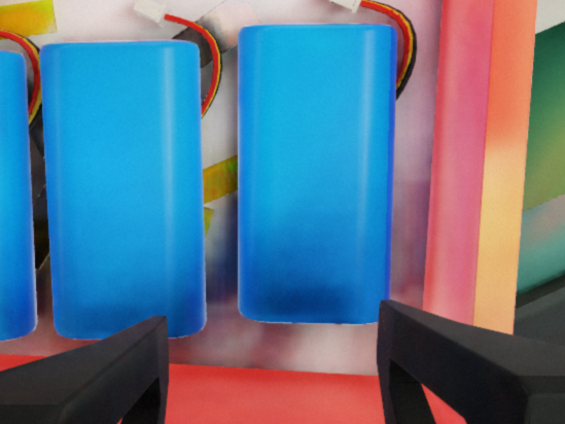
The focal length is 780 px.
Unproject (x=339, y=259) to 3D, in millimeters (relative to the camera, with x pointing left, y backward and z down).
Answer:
(-13, -176, 11)

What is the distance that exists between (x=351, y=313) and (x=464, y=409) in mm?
74

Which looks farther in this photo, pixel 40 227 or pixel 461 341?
pixel 40 227

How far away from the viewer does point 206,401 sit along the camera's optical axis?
0.611 ft

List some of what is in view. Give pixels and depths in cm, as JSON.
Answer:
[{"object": "blue battery", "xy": [106, 235], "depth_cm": 17.4}]

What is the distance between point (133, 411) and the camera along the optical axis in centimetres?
14.6

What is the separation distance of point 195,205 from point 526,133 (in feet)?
0.240

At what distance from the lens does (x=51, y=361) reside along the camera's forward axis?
109mm

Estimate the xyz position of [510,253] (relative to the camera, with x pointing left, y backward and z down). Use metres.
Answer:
(-0.044, -0.153, 0.008)

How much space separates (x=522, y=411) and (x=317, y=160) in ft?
0.314

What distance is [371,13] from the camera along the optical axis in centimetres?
18.7

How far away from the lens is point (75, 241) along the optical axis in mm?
174

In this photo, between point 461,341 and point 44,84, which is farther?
point 44,84

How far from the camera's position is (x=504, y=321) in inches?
6.10

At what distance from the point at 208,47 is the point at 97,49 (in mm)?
30

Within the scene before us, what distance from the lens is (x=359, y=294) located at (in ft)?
0.582

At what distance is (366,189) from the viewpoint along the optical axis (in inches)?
6.86

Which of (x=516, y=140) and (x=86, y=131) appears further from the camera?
(x=86, y=131)
